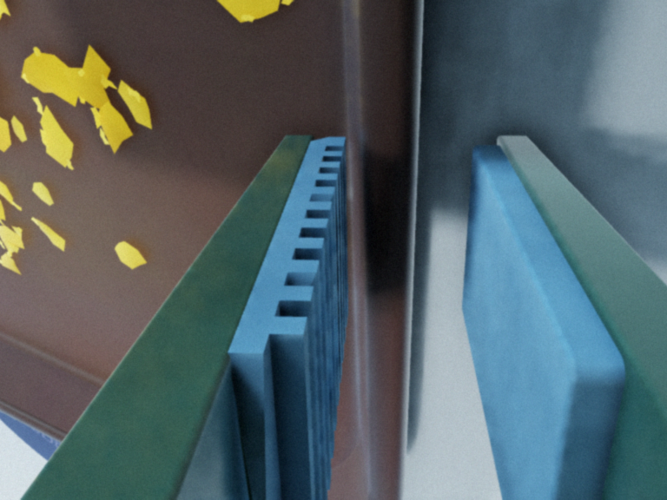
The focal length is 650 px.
Could you check which is nearer to the camera, the spot at pixel (27, 331) or the spot at pixel (475, 230)?

The spot at pixel (475, 230)

Find the distance between the spot at pixel (475, 230) and the spot at pixel (439, 0). Use centimeters. A rough figure will do. Don't use digits.

Three centimetres

Quick sanity check: the spot at pixel (260, 291) more than 8 centimetres out from the camera? Write 1 for yes and 0 for no.

0

